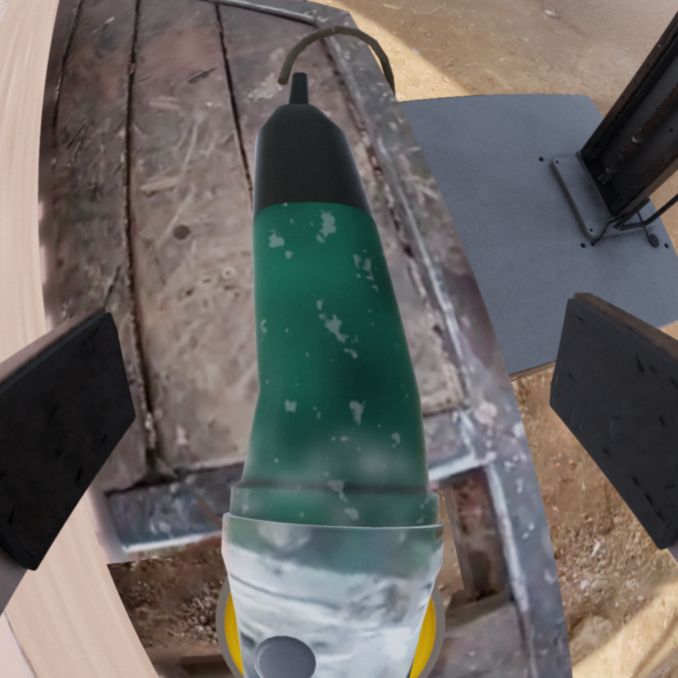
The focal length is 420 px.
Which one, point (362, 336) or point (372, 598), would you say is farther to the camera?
point (362, 336)

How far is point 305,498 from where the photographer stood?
0.11 meters

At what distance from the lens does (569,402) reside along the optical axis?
2.88 inches

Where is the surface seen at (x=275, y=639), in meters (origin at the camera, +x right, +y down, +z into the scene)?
(-0.018, 0.085, 0.098)

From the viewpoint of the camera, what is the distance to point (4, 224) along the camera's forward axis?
180 millimetres

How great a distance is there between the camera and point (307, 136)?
17.4cm

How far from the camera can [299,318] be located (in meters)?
0.14

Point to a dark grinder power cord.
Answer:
[293, 55]

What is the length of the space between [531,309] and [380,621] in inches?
23.73

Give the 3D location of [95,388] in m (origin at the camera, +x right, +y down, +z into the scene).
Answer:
(-0.043, 0.009, 0.066)

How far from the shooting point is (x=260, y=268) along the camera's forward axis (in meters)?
0.15

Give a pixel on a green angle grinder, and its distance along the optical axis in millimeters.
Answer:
[344, 557], 105 millimeters

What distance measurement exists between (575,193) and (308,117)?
2.183ft

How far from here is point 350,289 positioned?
0.464 feet

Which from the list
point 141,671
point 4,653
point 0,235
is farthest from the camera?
point 0,235

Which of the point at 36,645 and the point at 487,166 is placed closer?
the point at 36,645

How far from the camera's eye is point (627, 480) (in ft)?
0.17

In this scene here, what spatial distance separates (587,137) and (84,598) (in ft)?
3.31

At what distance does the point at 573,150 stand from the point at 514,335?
434mm
